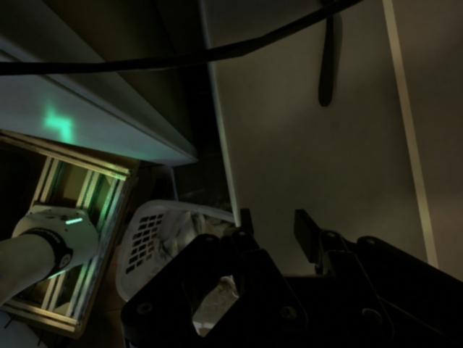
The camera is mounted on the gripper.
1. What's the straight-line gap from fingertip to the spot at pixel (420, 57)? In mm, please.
268 millimeters.
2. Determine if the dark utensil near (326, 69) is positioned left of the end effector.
Nope.
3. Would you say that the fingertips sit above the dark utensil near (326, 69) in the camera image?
Nope.
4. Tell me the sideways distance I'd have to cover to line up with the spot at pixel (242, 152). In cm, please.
Left: 1.7 centimeters.
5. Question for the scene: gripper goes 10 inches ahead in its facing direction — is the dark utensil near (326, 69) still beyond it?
Nope.
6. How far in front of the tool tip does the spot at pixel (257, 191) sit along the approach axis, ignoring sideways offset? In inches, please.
3.6 inches.
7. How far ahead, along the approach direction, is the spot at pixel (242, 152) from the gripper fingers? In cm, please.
10.4 centimeters.
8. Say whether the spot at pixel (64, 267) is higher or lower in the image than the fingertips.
Lower.
